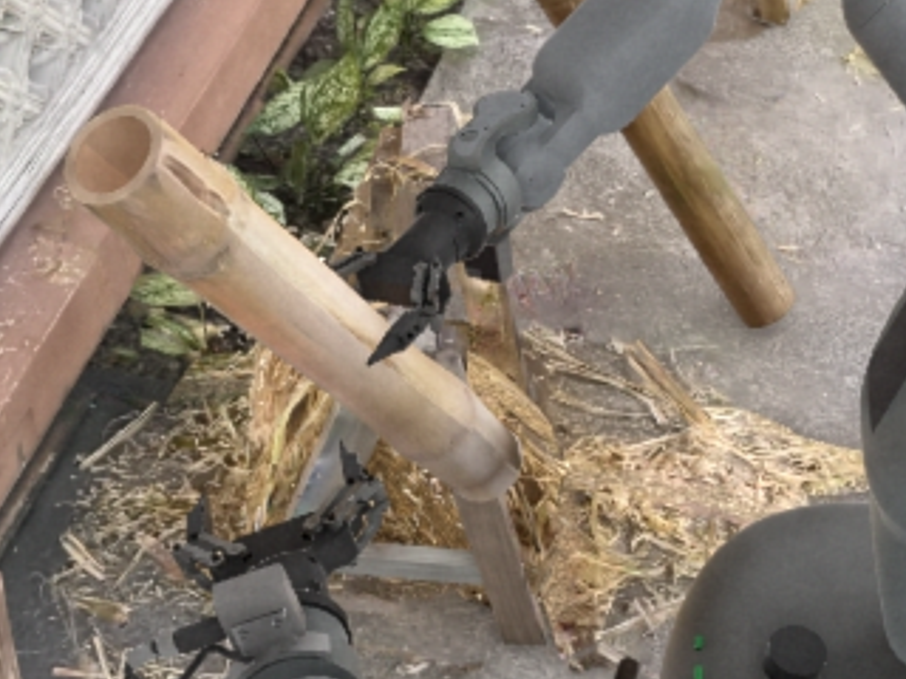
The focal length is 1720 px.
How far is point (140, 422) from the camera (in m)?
2.167
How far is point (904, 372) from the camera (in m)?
1.367
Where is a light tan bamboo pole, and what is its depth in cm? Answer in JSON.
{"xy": [188, 216], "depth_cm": 113.2}
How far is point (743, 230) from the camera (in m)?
2.312
